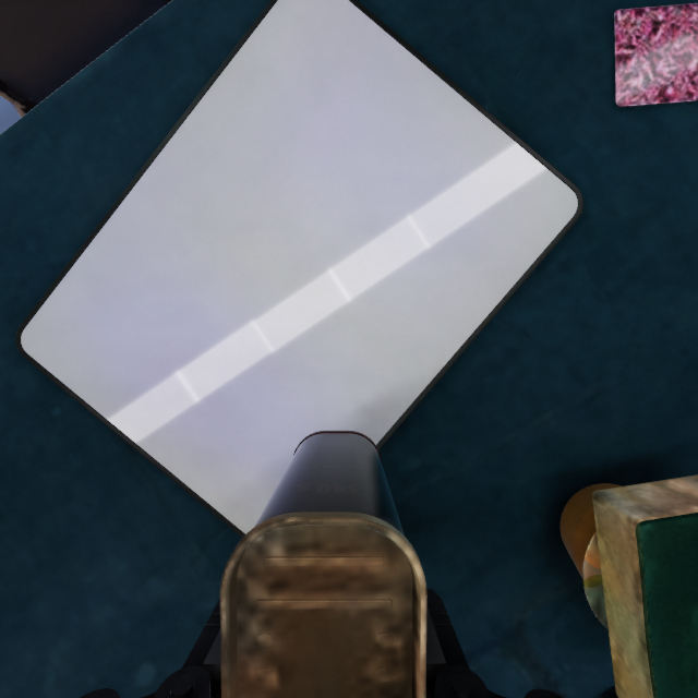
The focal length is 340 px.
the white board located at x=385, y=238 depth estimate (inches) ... 8.3
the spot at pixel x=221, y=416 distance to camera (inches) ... 8.7
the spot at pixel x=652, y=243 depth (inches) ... 8.4
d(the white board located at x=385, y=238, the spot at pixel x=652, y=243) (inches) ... 6.5
